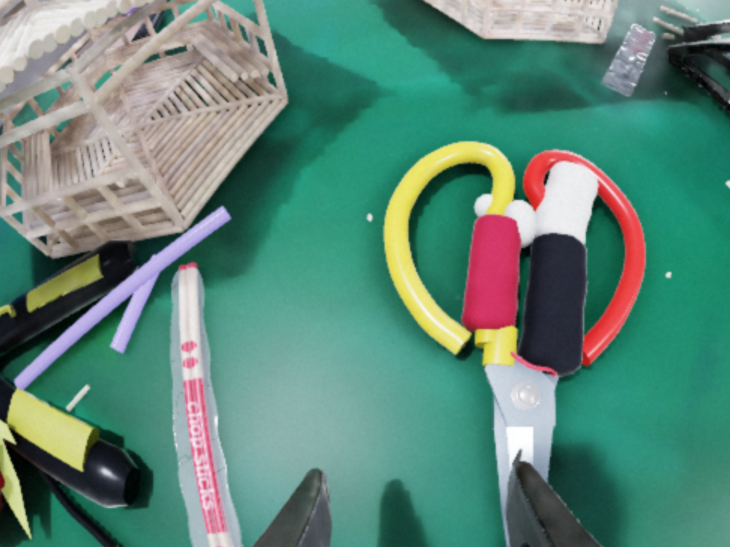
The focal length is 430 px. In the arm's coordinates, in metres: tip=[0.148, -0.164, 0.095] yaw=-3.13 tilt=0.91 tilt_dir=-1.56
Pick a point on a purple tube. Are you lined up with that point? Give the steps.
Purple tube: pixel (98, 310)
Going straight down, the gripper lands at: (417, 476)
Error right in the image ~ -0.144 m
Error up in the image ~ 0.055 m
Image right, in the arm's axes = (cos(yaw), sin(yaw)) = (cos(-3.13), sin(-3.13)) = (-1.000, -0.012)
Image up, in the arm's axes = (-sin(yaw), cos(yaw)) = (0.012, -1.000)
Move = error right * image right + error up * image up = -0.144 * (-1.000, -0.012) + 0.055 * (0.012, -1.000) = (0.145, -0.053) m
New position = tip + move = (0.148, -0.164) + (0.145, -0.053) = (0.293, -0.217) m
Distance to move = sqrt(0.145**2 + (-0.053)**2) = 0.154 m
Lined up (within 0.02 m)? 0.154 >= 0.02, so no
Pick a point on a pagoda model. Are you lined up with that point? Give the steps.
Pagoda model: pixel (83, 2)
Going straight down, the gripper lands at: (417, 476)
Error right in the image ~ -0.111 m
Error up in the image ~ 0.120 m
Image right, in the arm's axes = (cos(yaw), sin(yaw)) = (cos(-3.13), sin(-3.13)) = (-1.000, -0.012)
Image up, in the arm's axes = (-sin(yaw), cos(yaw)) = (0.012, -1.000)
Move = error right * image right + error up * image up = -0.111 * (-1.000, -0.012) + 0.120 * (0.012, -1.000) = (0.112, -0.119) m
New position = tip + move = (0.148, -0.164) + (0.112, -0.119) = (0.260, -0.283) m
Distance to move = sqrt(0.112**2 + (-0.119)**2) = 0.163 m
Lined up (within 0.02 m)? 0.163 >= 0.02, so no
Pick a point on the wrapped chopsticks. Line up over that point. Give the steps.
Wrapped chopsticks: pixel (203, 451)
Going straight down, the gripper lands at: (417, 476)
Error right in the image ~ -0.082 m
Error up in the image ~ 0.003 m
Image right, in the arm's axes = (cos(yaw), sin(yaw)) = (cos(-3.13), sin(-3.13)) = (-1.000, -0.012)
Image up, in the arm's axes = (-sin(yaw), cos(yaw)) = (0.012, -1.000)
Move = error right * image right + error up * image up = -0.082 * (-1.000, -0.012) + 0.003 * (0.012, -1.000) = (0.082, -0.002) m
New position = tip + move = (0.148, -0.164) + (0.082, -0.002) = (0.230, -0.166) m
Distance to move = sqrt(0.082**2 + (-0.002)**2) = 0.082 m
Already lined up (within 0.02 m)? 0.082 >= 0.02, so no
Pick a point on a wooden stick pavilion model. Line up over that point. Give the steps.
Wooden stick pavilion model: pixel (491, 2)
Going straight down, the gripper lands at: (417, 476)
Error right in the image ~ 0.047 m
Error up in the image ~ 0.254 m
Image right, in the arm's axes = (cos(yaw), sin(yaw)) = (cos(-3.13), sin(-3.13)) = (-1.000, -0.012)
Image up, in the arm's axes = (-sin(yaw), cos(yaw)) = (0.012, -1.000)
Move = error right * image right + error up * image up = 0.047 * (-1.000, -0.012) + 0.254 * (0.012, -1.000) = (-0.044, -0.255) m
New position = tip + move = (0.148, -0.164) + (-0.044, -0.255) = (0.104, -0.419) m
Distance to move = sqrt((-0.044)**2 + (-0.255)**2) = 0.259 m
Already lined up (within 0.02 m)? 0.259 >= 0.02, so no
